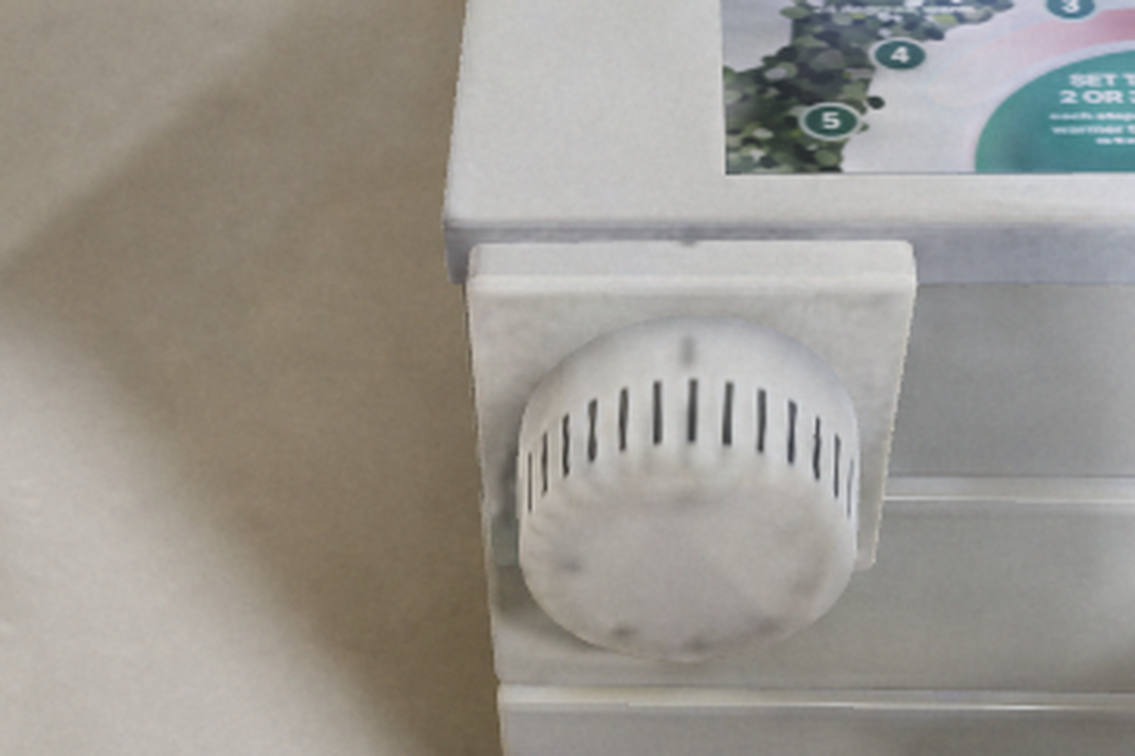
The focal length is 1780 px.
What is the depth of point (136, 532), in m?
0.58
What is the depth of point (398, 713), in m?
0.66
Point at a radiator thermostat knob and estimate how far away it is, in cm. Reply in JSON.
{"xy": [642, 513], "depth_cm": 30.4}
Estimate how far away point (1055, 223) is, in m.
0.31
